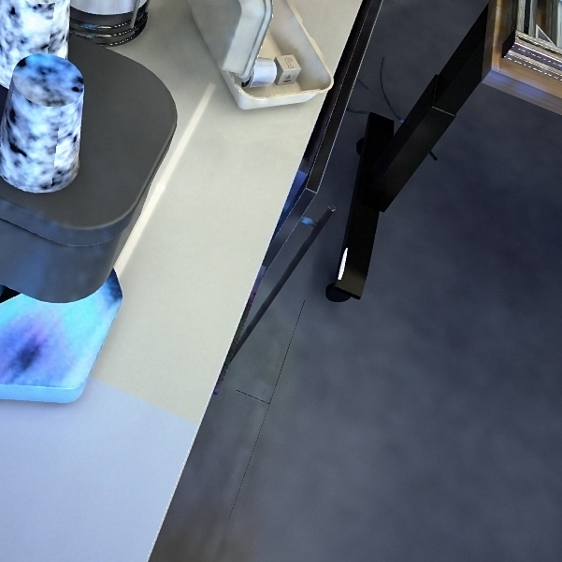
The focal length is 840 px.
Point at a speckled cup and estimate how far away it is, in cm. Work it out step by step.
Position in the image: (41, 109)
Edge pixels: (33, 192), (42, 53)
Size in the image = sqrt((42 - 33)^2 + (192 - 53)^2) = 139 px
Physical size: about 10.0 cm
Distance = focal length * physical size / size in the image = 840 * 10.0 / 139 = 60.4 cm
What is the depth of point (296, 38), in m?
1.233
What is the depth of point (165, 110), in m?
0.694
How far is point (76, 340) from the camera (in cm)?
88.6
